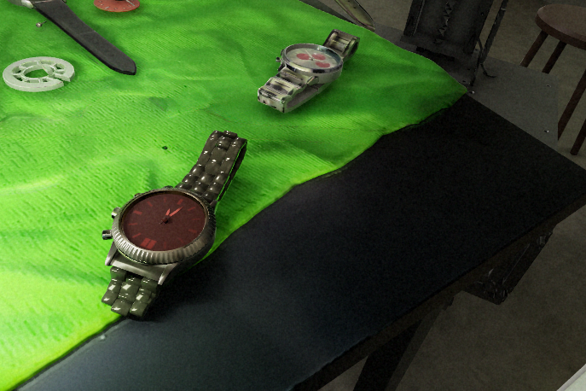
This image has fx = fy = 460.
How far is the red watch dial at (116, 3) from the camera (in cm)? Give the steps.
Actual size ≈ 3.4 cm
Endpoints: (93, 1), (138, 6)
Apparent size = √((138 - 93)² + (6 - 1)²) = 45 px
Distance from the camera = focal length × actual size / apparent size = 460 × 3.4 / 45 = 34.8 cm
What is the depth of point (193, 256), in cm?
17.2
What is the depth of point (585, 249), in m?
1.198
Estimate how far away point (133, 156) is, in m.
0.234
